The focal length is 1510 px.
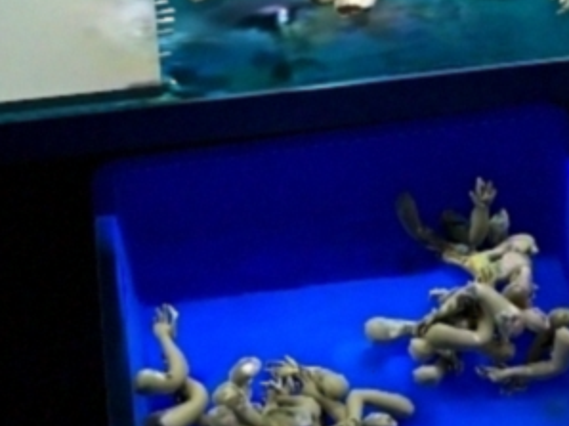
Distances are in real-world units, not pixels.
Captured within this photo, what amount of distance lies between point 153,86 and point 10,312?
86.5cm

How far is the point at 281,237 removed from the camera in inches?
49.63

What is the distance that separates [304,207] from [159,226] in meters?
0.120

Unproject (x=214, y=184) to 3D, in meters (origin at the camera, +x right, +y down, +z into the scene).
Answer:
(-0.056, -0.023, 1.227)

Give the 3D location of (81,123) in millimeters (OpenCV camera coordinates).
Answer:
(-150, -66, 1133)

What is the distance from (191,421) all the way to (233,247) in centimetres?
21.7

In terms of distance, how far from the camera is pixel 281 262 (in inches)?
48.86

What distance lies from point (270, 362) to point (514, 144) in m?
0.277

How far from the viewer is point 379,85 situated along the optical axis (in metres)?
1.135

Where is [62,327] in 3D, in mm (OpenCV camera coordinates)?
(-276, 143, 1902)

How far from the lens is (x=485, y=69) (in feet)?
3.724

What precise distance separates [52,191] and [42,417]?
38.1 centimetres

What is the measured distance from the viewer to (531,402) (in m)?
1.125

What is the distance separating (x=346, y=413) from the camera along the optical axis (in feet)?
3.582

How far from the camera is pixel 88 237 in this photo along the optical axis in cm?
200.8

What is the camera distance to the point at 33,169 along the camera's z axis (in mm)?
2107

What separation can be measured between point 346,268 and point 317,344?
0.083m

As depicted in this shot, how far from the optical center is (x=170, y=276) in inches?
48.77
